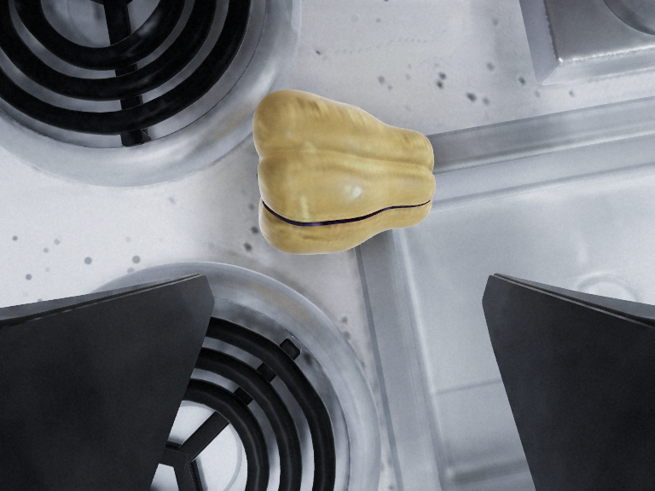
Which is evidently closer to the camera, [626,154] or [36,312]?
[36,312]

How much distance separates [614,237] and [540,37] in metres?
0.125

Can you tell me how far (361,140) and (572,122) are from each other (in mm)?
94

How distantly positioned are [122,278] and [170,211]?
0.095 ft

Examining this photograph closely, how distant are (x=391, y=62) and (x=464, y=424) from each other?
0.584 feet

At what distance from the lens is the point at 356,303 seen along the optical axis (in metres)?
0.170

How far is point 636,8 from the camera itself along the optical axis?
0.147 metres

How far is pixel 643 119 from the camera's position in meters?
0.165

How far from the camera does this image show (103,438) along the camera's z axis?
80mm

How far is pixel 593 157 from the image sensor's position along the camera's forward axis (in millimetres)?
188

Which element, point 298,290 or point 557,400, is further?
point 298,290

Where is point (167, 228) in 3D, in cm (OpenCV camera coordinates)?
(-5.9, -0.6, 17.6)

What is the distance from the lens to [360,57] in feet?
0.578

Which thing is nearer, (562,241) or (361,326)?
(361,326)

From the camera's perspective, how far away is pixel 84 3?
177 mm

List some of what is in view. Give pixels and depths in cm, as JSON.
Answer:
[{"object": "yellow bell pepper", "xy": [301, 137], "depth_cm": 12.2}]

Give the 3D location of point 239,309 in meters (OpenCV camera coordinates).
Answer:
(-0.031, 0.023, 0.167)

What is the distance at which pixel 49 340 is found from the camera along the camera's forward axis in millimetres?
67
